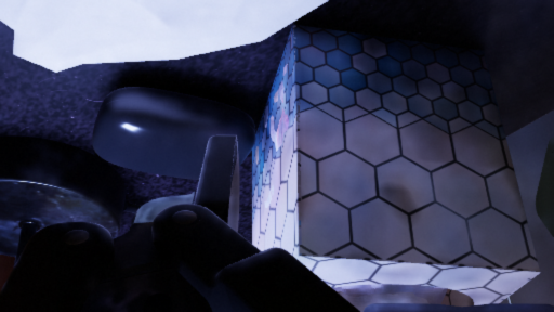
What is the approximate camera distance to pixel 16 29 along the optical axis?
31.8 cm

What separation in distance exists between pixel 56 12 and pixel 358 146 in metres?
0.155

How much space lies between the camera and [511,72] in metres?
0.371

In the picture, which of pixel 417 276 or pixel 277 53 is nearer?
pixel 417 276

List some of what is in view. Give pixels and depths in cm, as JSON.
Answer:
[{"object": "black computer mouse", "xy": [155, 126], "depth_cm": 35.2}]

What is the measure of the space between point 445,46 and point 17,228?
0.302 meters

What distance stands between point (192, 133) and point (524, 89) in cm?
19.5

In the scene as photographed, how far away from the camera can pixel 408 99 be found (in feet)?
1.050

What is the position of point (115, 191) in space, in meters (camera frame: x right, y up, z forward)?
(-0.109, -0.024, 0.439)

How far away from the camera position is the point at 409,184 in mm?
291

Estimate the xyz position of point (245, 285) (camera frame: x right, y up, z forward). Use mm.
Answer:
(-5, -19, 94)

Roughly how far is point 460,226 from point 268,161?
0.114 m

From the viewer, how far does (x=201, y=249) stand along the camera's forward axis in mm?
109

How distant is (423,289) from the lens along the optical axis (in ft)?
1.077

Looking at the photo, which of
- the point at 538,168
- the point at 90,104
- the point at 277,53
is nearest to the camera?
the point at 277,53

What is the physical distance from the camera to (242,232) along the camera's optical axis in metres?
0.531

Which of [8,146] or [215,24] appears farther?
[8,146]

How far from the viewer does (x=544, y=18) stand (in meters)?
0.336
